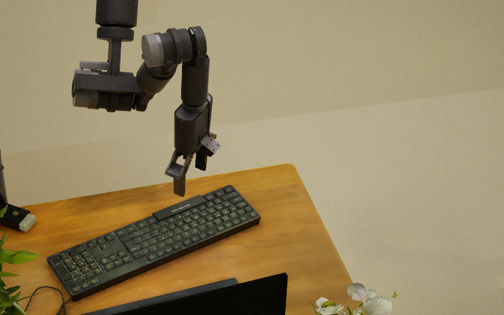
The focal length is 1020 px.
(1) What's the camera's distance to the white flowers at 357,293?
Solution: ~1.75 metres
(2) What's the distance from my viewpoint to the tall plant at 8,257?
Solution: ~1.48 metres
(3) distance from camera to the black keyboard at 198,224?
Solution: ~2.09 metres
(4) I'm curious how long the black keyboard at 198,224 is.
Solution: ~0.43 metres
